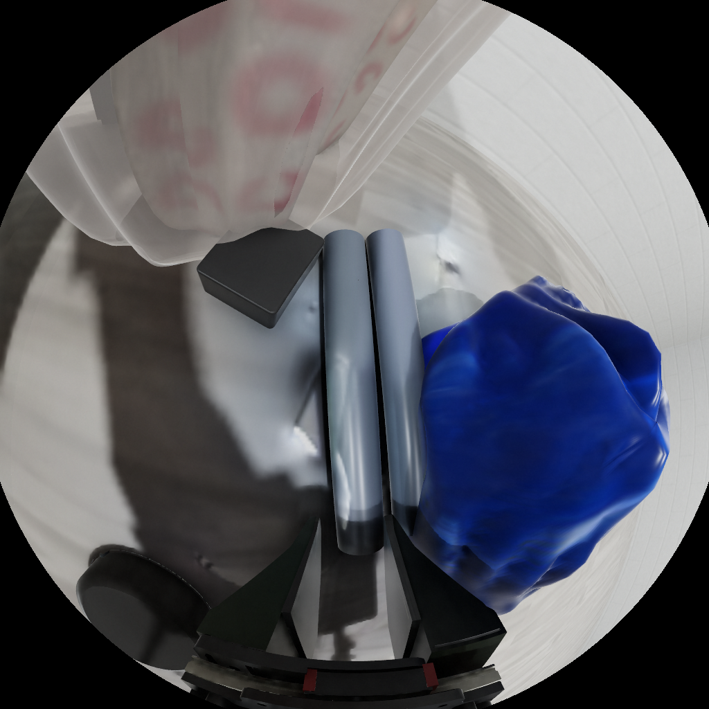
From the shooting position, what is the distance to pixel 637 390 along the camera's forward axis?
3.4 cm

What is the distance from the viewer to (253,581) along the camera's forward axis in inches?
2.32

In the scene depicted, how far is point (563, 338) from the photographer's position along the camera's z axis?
0.182 feet

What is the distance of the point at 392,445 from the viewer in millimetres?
122

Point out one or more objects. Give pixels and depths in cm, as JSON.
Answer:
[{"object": "blue plastic bag", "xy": [591, 408], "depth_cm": 4.2}, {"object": "round ashtray", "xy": [174, 584], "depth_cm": 7.2}, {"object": "small black box", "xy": [257, 264], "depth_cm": 10.8}]

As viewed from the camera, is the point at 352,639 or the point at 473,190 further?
the point at 473,190

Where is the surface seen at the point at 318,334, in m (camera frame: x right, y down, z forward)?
(-0.019, -0.011, 0.136)

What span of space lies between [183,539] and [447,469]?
13.3 centimetres

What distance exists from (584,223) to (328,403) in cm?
58.1

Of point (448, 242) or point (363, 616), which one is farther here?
point (448, 242)

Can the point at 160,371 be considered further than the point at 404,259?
No

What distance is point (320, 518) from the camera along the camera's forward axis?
0.381 feet

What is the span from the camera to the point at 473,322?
10.1cm

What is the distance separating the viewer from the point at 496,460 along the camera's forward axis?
6.8cm

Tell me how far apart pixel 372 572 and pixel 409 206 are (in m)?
0.262

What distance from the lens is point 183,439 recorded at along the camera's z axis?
10.1cm

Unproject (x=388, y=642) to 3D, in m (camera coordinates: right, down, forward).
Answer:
(0.025, 0.214, 0.105)

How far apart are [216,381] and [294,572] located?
0.091m
